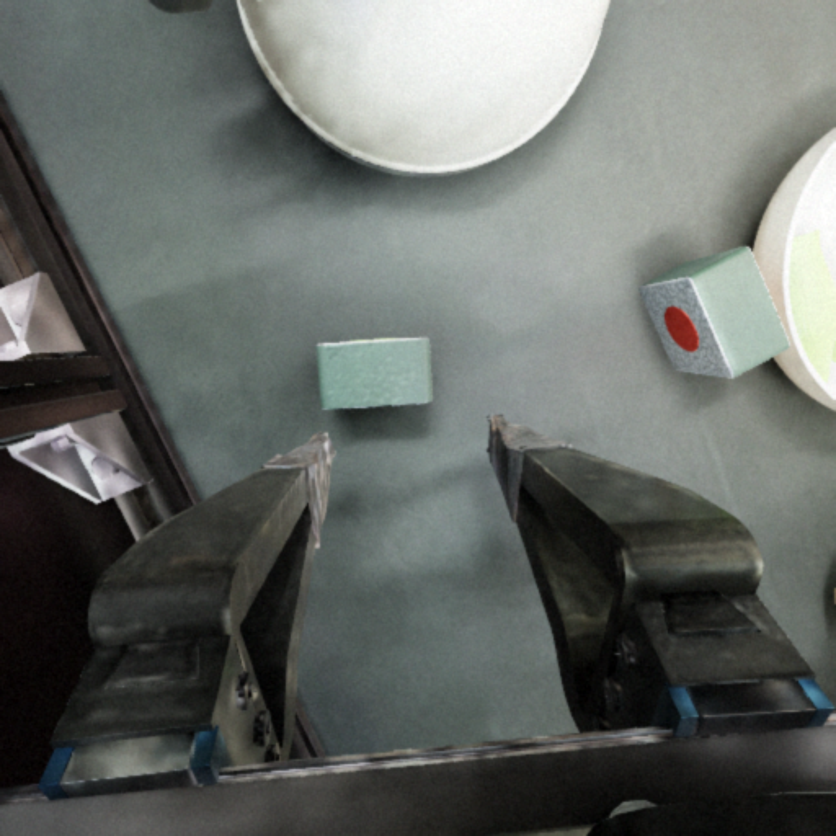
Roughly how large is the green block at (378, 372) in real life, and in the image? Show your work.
Real size ~ 3.6 cm
Edges: (318, 376), (431, 369)
Size in pixels = sqrt((431 - 318)**2 + (376 - 369)**2) = 113 px
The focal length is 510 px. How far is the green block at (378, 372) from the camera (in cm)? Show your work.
Depth = focal length * real size / size in pixels = 510 * 3.6 / 113 = 16.2 cm
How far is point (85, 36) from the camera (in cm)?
18.0
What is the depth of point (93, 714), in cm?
6.3
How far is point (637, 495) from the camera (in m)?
0.090
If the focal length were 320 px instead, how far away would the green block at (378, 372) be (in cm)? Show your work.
Depth = focal length * real size / size in pixels = 320 * 3.6 / 113 = 10.2 cm
